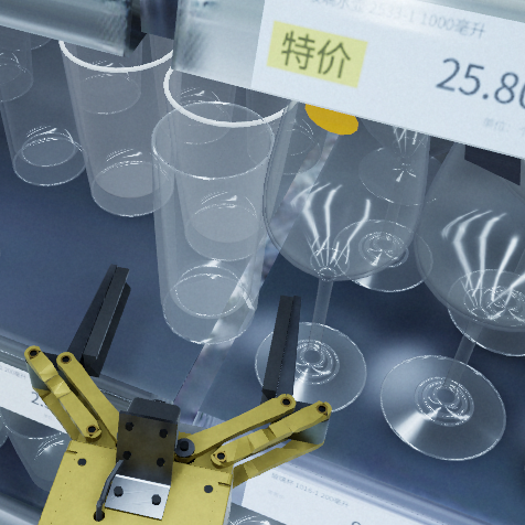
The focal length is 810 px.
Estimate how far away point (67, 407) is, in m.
0.416
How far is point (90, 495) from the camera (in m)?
0.378
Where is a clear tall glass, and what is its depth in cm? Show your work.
Position in the image: (231, 163)
Endpoints: (195, 343), (216, 101)
Apparent size = sqrt((216 - 195)^2 + (343 - 101)^2) = 243 px
True size: about 15.1 cm
Distance = focal length * true size / apparent size = 810 * 15.1 / 243 = 50.3 cm
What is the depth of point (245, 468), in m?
0.424
